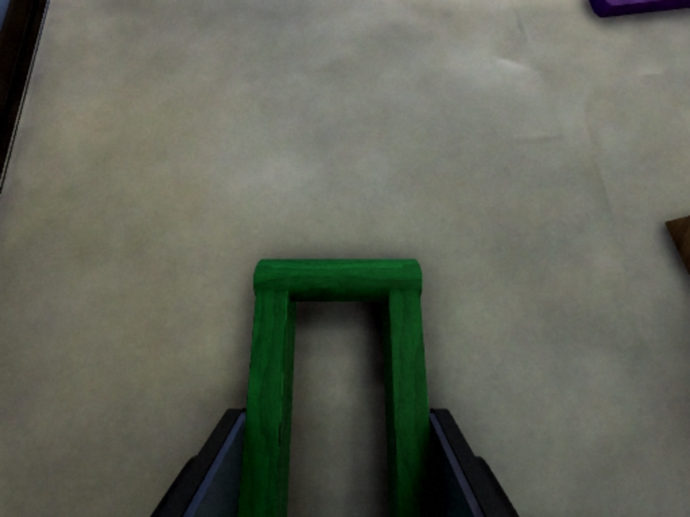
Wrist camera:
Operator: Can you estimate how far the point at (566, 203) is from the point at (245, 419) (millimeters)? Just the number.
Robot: 174
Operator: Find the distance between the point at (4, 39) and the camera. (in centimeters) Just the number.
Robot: 11.3
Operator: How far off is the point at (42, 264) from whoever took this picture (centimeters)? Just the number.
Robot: 9.8
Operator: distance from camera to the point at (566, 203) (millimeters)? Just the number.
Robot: 106
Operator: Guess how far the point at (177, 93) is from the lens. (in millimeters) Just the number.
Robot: 120
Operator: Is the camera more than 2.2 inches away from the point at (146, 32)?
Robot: yes
